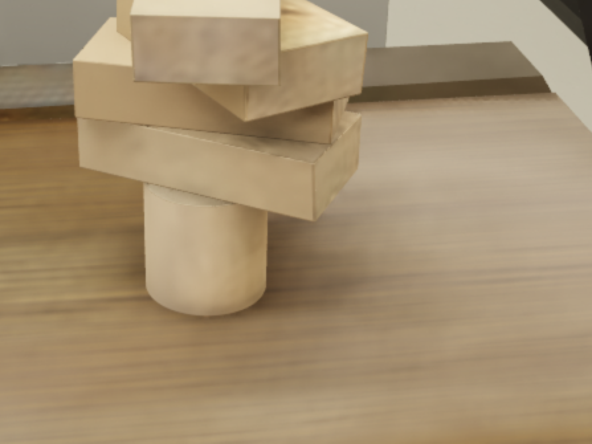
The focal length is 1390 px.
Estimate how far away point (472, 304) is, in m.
0.336
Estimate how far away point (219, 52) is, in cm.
26.3
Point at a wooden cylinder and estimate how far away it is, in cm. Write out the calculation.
Location: (192, 256)
Opposite edges: (146, 249), (265, 249)
Size in the image = 265 − 146 = 119 px
Real size ≈ 2.9 cm
Distance from the camera = focal length × real size / size in the image = 1390 × 2.9 / 119 = 33.9 cm
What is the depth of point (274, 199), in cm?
31.2
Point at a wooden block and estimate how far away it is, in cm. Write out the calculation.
Location: (268, 161)
Opposite edges: (98, 172), (358, 165)
Size in the image = √((358 − 98)² + (172 − 165)²) = 260 px
Real size ≈ 6.2 cm
Distance from the camera = focal length × real size / size in the image = 1390 × 6.2 / 260 = 33.1 cm
